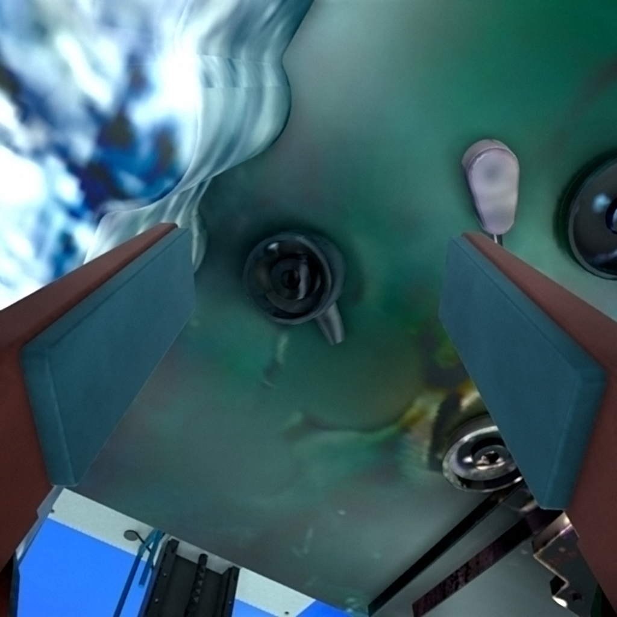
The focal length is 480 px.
fingers to the point at (191, 517) how far
1. 81 mm
2. 542 mm
3. 153 mm
4. 288 mm
4
fingers to the point at (37, 129) how far
1. 25 mm
2. 45 mm
3. 155 mm
4. 84 mm
4
fingers to the point at (456, 231) how far
1. 94 mm
2. 141 mm
2
